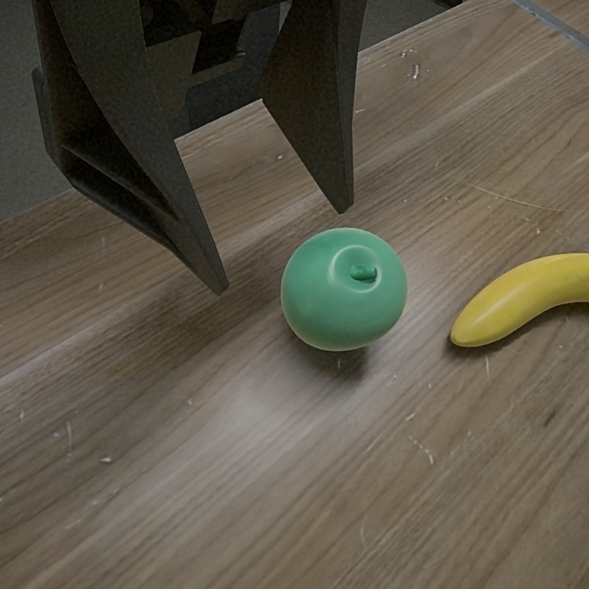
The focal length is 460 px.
- In three-dimensional space, how far apart are the yellow toy banana at pixel x=540, y=282 and pixel x=418, y=406?
Options: 11.1 centimeters | 18.4 centimeters
- 11.1 centimeters
- Camera distance of the green toy apple at pixel x=319, y=292?
Options: 23.1 centimeters | 47.2 centimeters | 96.8 centimeters | 198.5 centimeters
- 23.1 centimeters
- Let me know the depth of pixel x=537, y=276.
Options: 8.8 centimeters | 16.1 centimeters | 29.2 centimeters
- 29.2 centimeters
